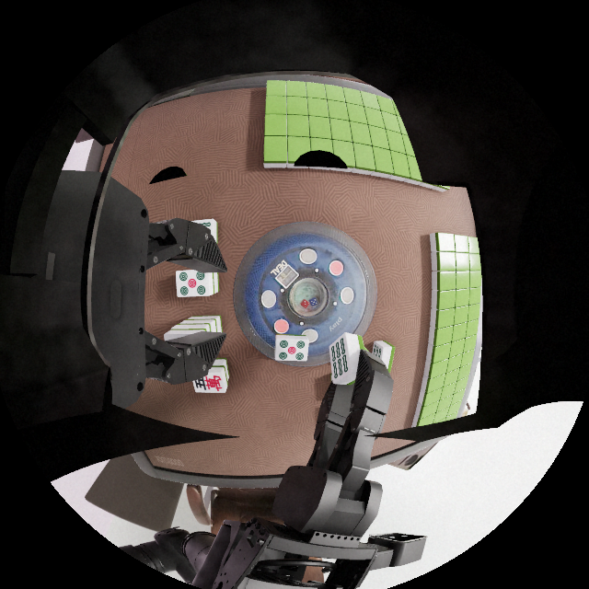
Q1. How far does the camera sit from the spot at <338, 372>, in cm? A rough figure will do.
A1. 22cm

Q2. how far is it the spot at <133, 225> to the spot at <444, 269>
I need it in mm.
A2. 434mm

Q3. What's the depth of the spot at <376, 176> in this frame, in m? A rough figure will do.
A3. 0.32m

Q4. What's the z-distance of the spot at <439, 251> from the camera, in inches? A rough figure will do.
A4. 13in

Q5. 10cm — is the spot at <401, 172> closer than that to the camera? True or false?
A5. false

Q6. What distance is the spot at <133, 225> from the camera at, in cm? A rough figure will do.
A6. 6cm

